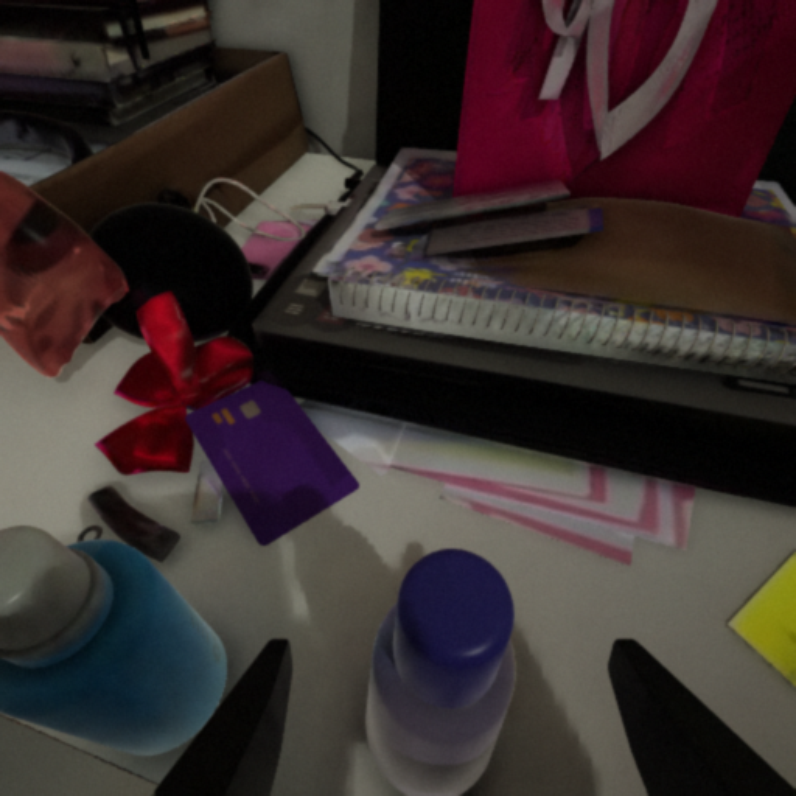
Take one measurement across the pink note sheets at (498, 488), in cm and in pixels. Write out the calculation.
True size ≈ 15.7 cm
Edge pixels: (356, 457), (688, 531)
Size in pixels = sqrt((688 - 356)^2 + (531 - 457)^2) = 340 px
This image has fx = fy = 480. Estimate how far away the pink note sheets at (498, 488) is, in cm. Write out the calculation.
Distance from the camera = focal length * true size / size in pixels = 480 * 15.7 / 340 = 22.2 cm
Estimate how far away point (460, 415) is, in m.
0.245
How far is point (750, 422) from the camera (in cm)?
23.1
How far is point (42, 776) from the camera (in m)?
0.754
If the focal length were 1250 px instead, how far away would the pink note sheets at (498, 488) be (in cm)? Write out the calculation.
Distance from the camera = focal length * true size / size in pixels = 1250 * 15.7 / 340 = 57.7 cm
